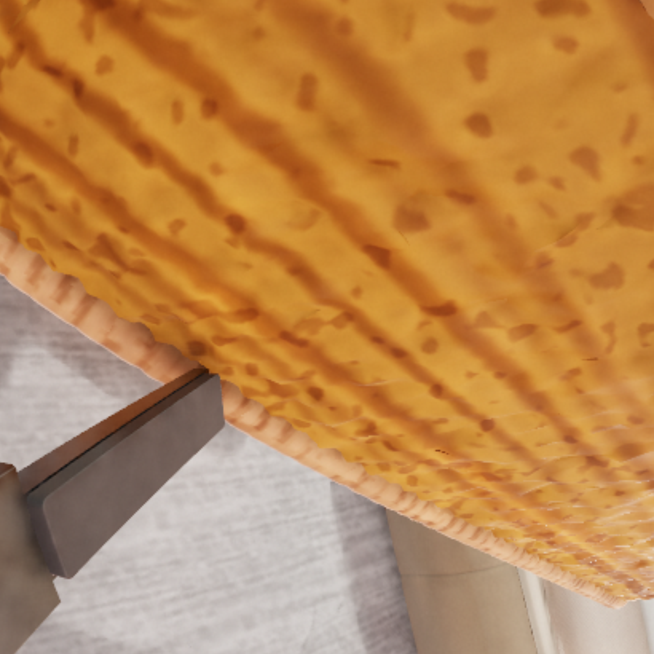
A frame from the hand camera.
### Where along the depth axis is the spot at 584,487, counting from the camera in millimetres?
128 mm

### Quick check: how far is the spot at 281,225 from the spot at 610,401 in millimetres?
74 mm

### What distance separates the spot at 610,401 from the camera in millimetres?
95 mm

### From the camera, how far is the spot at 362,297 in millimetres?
86 mm

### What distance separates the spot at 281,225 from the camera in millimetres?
78 mm

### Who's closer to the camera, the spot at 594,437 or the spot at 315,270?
The spot at 315,270

